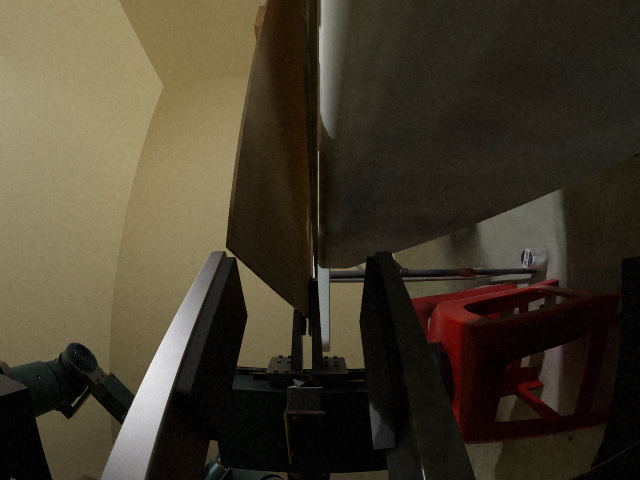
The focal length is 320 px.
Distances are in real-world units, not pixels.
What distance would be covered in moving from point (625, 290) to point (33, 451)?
843 millimetres

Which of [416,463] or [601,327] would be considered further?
[601,327]

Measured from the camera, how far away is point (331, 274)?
2.951ft

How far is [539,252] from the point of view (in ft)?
2.804

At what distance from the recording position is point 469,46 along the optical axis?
0.016m

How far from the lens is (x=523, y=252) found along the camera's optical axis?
2.928ft

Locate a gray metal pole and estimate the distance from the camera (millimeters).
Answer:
(472,272), 903 millimeters

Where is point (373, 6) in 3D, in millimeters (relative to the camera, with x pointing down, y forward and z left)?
(-14, 15, -3)

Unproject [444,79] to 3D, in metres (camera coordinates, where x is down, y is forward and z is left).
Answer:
(-0.012, 0.020, -0.009)

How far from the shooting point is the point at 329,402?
0.217 meters

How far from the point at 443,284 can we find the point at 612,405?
4.935 ft

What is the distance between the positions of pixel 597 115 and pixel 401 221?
0.184 ft

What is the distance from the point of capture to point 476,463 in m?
1.109

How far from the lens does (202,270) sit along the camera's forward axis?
0.073 meters

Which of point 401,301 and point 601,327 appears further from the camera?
point 601,327

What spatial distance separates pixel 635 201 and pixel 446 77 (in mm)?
882

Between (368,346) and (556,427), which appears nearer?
(368,346)

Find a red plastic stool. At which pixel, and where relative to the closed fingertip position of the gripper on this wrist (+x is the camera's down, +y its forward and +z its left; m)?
(480, 370), offset (0.235, 0.426, -0.312)

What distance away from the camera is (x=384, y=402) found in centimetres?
5.1
